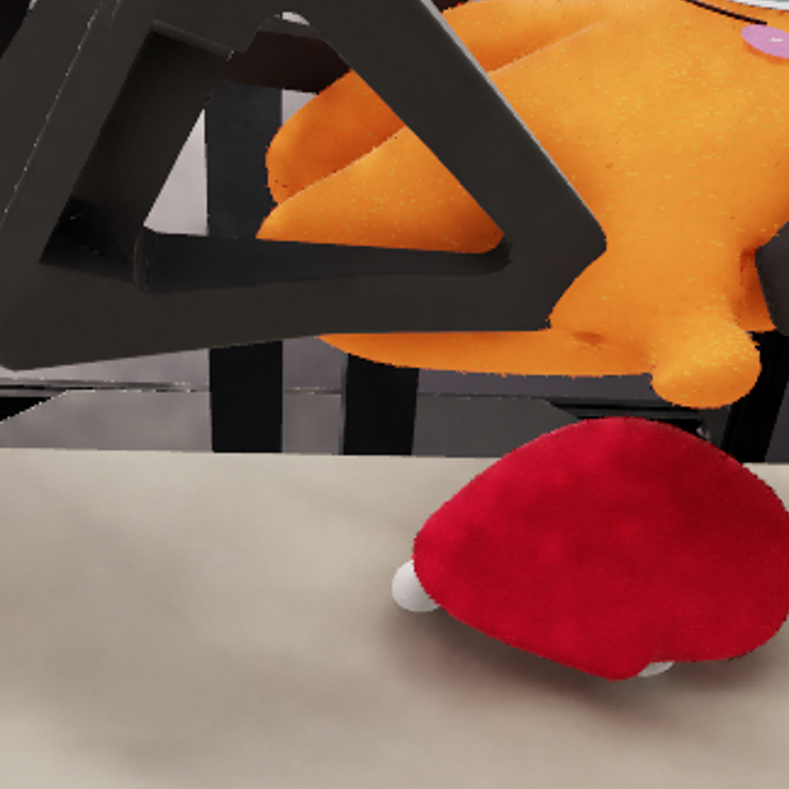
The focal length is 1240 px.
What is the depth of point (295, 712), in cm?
23.9
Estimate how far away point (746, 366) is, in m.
0.161
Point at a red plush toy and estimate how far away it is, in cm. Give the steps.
Pixel: (624, 573)
Endpoints: (567, 664), (656, 421)
Size in pixels = √((656 - 567)² + (664 - 421)²) = 259 px
Physical size ≈ 5.3 cm
Depth = focal length · physical size / size in pixels = 1240 · 5.3 / 259 = 25.4 cm
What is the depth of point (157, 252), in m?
0.150
